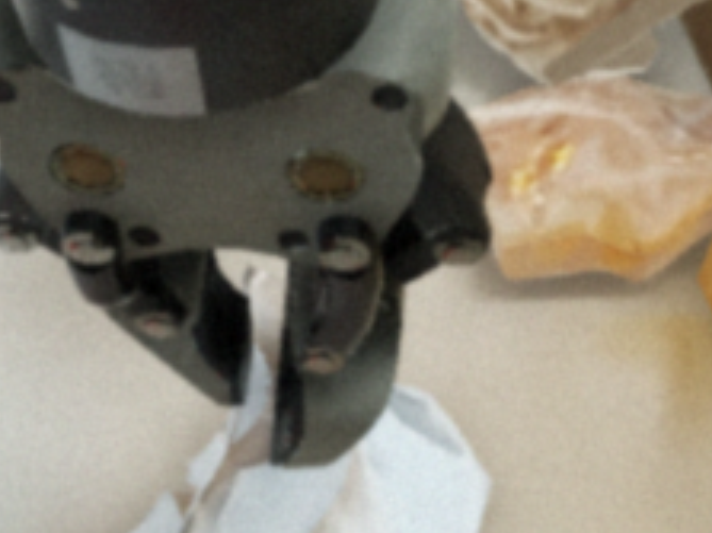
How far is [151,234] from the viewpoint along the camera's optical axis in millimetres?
246

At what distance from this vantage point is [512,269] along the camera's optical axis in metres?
0.411

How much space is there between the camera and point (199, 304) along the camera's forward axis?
0.284m

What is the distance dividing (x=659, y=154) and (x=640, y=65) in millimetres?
76

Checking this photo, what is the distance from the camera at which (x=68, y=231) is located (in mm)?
241

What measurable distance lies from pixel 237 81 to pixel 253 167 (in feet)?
0.099

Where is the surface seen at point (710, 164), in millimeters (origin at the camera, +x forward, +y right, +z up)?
(417, 102, 29)

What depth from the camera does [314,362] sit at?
26.5 cm

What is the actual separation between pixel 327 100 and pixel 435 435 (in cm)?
17.3

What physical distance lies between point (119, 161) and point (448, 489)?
0.161m

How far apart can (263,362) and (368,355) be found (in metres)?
0.053

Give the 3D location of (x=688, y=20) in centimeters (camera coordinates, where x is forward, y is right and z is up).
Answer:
(50.3, 11.5, 8.5)

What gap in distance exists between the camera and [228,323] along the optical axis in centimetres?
30.3

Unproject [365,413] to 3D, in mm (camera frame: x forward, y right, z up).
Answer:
(273, 2, -28)

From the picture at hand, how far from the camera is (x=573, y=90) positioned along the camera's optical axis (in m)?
0.434

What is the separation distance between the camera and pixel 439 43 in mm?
219

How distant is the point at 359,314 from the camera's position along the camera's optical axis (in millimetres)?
251
